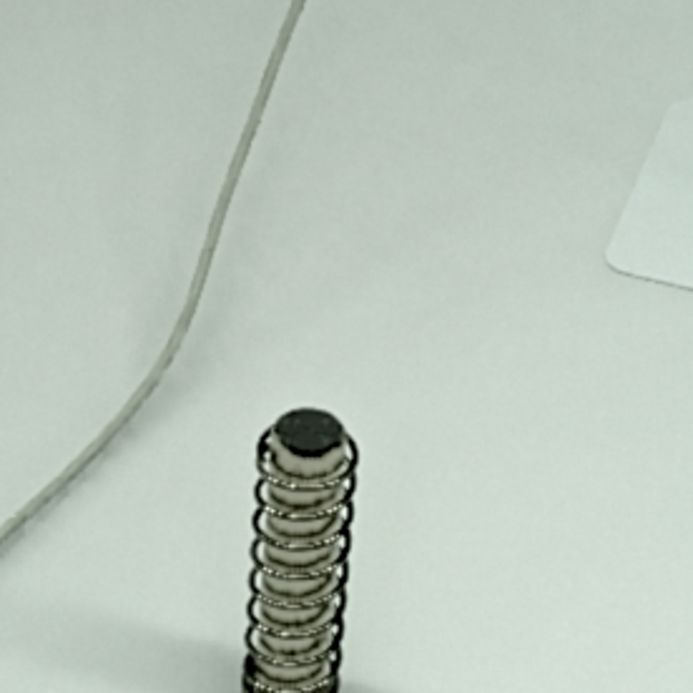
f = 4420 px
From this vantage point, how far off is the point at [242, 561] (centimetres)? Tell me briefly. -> Roughly 74.2 cm from the viewpoint.
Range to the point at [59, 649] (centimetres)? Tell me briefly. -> About 72.3 cm from the camera.
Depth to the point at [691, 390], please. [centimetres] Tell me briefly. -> Looks like 78.3 cm.
